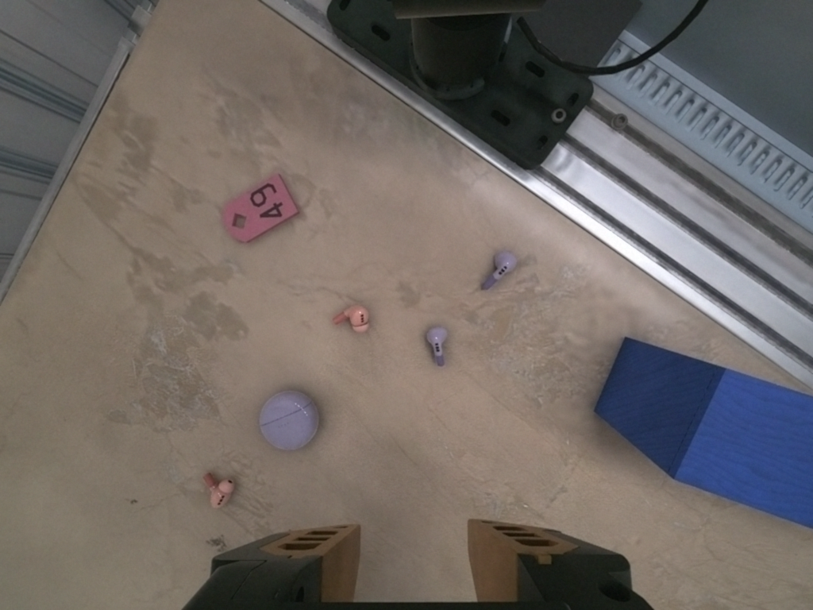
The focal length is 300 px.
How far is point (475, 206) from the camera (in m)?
0.241
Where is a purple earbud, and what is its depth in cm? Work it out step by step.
Location: (503, 260)
Edge pixels: (494, 284), (509, 252)
Apparent span = √((509 − 494)² + (284 − 252)²) = 35 px
Real span ≈ 2.7 cm
Depth = focal length × real span ÷ apparent span = 300 × 2.7 ÷ 35 = 23.1 cm
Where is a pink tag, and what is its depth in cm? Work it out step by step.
Location: (275, 210)
Edge pixels: (227, 228), (289, 192)
Apparent span = √((289 − 227)² + (228 − 192)²) = 72 px
Real span ≈ 6.4 cm
Depth = focal length × real span ÷ apparent span = 300 × 6.4 ÷ 72 = 26.7 cm
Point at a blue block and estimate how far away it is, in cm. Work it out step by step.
Location: (769, 458)
Edge pixels: (696, 487), (737, 371)
Apparent span = √((737 − 696)² + (487 − 371)²) = 123 px
Real span ≈ 6.6 cm
Depth = focal length × real span ÷ apparent span = 300 × 6.6 ÷ 123 = 16.1 cm
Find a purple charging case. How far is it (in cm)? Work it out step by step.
Location: (283, 414)
Edge pixels: (268, 441), (310, 399)
Apparent span = √((310 − 268)² + (441 − 399)²) = 59 px
Real span ≈ 4.9 cm
Depth = focal length × real span ÷ apparent span = 300 × 4.9 ÷ 59 = 24.9 cm
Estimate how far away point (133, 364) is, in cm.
28.3
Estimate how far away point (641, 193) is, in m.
0.236
